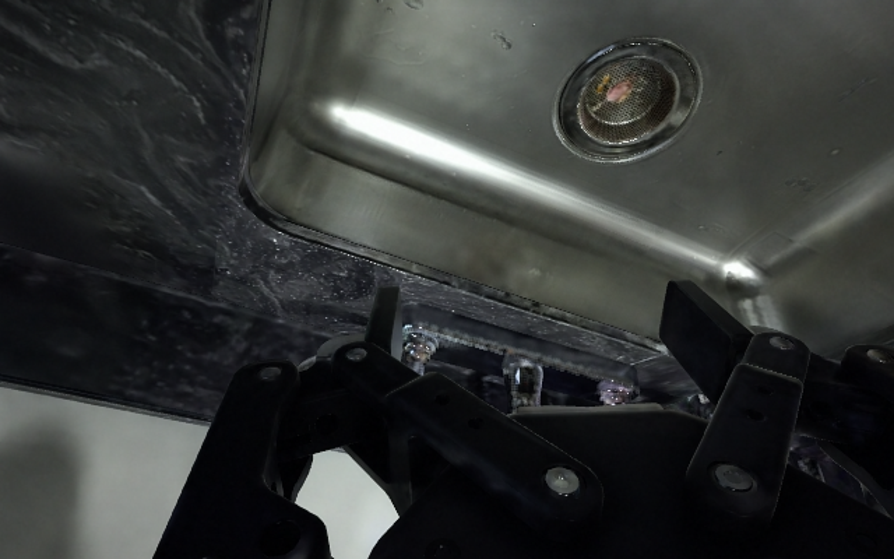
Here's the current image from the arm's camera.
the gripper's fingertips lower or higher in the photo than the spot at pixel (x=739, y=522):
higher
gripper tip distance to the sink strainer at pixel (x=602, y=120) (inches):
13
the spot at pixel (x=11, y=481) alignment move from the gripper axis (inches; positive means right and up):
(-12, -7)
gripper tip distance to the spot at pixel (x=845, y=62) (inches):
15
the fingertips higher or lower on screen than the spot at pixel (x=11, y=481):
higher
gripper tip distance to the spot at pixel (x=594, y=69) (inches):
12
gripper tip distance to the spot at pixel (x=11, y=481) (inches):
15
